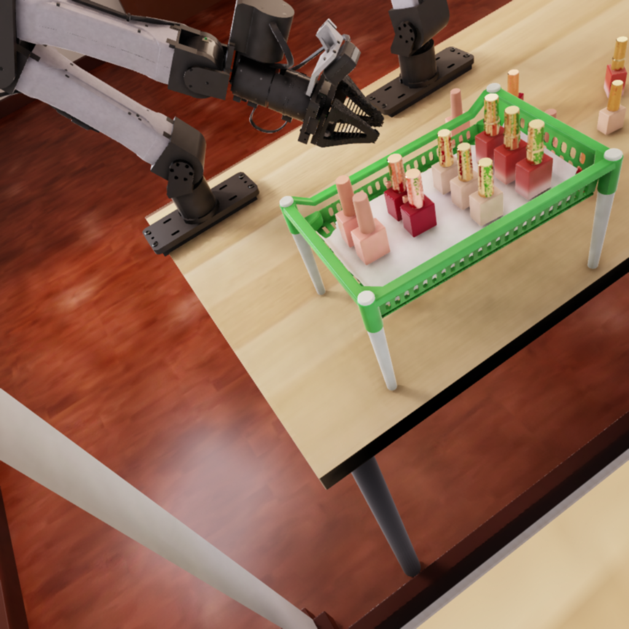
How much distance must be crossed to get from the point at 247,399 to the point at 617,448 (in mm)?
935

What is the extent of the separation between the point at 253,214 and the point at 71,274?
1.518m

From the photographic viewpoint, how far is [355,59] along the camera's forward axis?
0.678 m

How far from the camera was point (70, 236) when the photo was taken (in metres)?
2.327

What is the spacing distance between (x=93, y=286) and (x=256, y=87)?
1.564 metres

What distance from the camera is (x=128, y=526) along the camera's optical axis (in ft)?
1.627

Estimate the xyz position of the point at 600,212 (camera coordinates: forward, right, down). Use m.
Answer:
(0.602, 0.310, -0.110)

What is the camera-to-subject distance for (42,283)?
2.182m

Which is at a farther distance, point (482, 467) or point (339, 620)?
point (482, 467)

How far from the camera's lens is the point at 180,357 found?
175.8cm

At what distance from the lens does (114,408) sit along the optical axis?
1701 millimetres

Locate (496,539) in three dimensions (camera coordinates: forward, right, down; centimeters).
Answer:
(113.1, 37.0, 45.9)

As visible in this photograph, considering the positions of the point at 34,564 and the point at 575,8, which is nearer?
the point at 575,8

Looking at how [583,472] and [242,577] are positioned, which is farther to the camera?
[583,472]

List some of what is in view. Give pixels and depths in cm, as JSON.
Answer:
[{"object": "pale pink bottle", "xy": [617, 118], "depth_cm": 79.2}, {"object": "green rack", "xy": [370, 309], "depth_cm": 51.9}]

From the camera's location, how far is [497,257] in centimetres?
72.3

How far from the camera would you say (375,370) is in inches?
26.19

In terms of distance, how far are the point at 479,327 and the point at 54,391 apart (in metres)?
1.568
